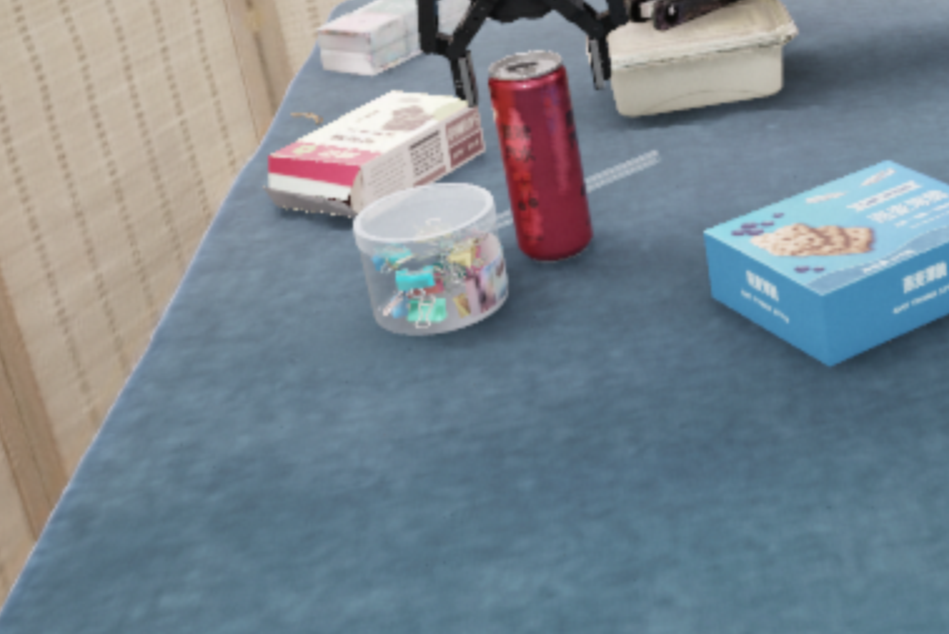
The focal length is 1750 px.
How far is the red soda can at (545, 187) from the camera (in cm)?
127.5
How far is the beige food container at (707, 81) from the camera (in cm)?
153.4
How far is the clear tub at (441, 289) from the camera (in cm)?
119.2
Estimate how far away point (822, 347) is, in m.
1.083
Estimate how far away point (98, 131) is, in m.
2.030
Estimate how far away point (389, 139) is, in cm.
143.1
